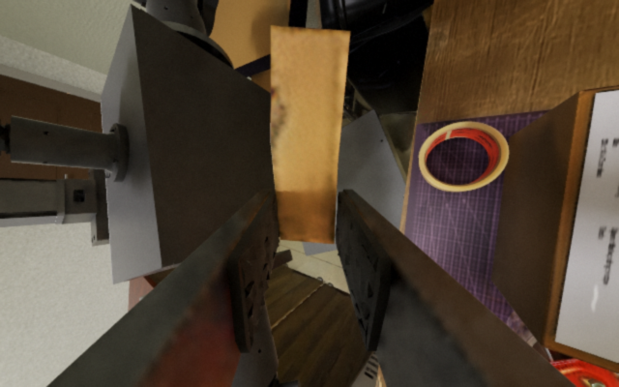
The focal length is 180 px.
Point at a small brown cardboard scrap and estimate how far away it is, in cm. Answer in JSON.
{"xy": [301, 197], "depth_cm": 7.1}
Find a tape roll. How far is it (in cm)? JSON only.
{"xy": [497, 159], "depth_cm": 22.6}
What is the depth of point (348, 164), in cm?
83.9
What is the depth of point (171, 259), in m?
0.15
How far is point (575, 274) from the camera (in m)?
0.14
